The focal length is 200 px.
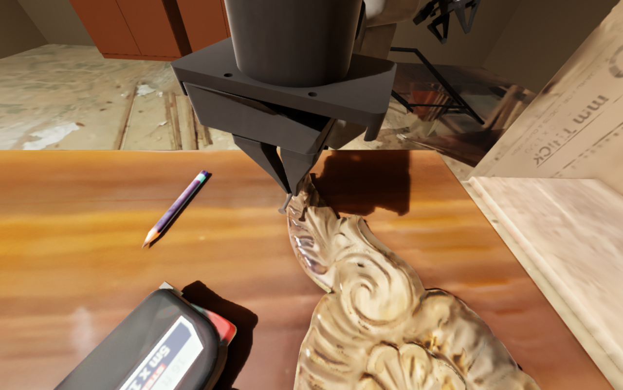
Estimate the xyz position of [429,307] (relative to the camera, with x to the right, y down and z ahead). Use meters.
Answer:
(0.091, 0.087, 0.155)

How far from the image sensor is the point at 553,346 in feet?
0.514

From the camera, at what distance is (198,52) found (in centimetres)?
10.5

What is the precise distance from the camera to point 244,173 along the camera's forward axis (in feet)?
0.818

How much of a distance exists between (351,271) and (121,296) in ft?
0.597

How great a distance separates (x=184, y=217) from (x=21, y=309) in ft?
0.388

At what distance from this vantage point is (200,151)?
0.269 metres

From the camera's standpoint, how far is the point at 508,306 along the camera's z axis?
173 millimetres

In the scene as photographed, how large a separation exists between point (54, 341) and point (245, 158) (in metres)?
0.216

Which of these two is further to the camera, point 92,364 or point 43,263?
point 43,263

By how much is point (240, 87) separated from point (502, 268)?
0.878 ft

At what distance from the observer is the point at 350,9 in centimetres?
7.5

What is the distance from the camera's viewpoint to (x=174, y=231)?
0.195 m

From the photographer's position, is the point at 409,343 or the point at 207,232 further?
the point at 207,232

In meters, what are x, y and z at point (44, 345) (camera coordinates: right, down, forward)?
(-0.181, 0.102, 0.136)

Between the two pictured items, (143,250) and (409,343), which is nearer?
(409,343)

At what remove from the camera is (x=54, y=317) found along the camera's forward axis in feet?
0.479
